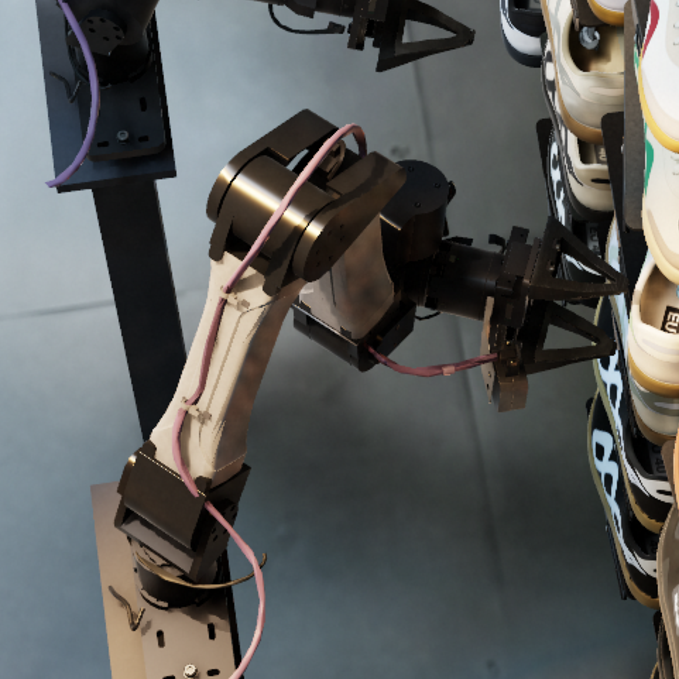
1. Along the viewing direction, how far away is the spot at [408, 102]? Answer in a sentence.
The z-distance from the camera to the spot at [408, 102] is 387 centimeters.
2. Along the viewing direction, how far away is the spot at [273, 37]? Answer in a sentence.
The z-distance from the camera to the spot at [273, 37] is 392 centimeters.
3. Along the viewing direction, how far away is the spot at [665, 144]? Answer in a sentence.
The z-distance from the camera to the spot at [665, 144] is 260 centimeters.
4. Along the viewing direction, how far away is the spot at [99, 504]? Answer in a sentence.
The z-distance from the camera to the spot at [99, 504] is 293 centimeters.
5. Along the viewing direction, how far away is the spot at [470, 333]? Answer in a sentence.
The z-distance from the camera to the spot at [470, 333] is 373 centimeters.
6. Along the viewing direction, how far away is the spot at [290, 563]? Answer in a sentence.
The z-distance from the camera to the spot at [290, 563] is 361 centimeters.
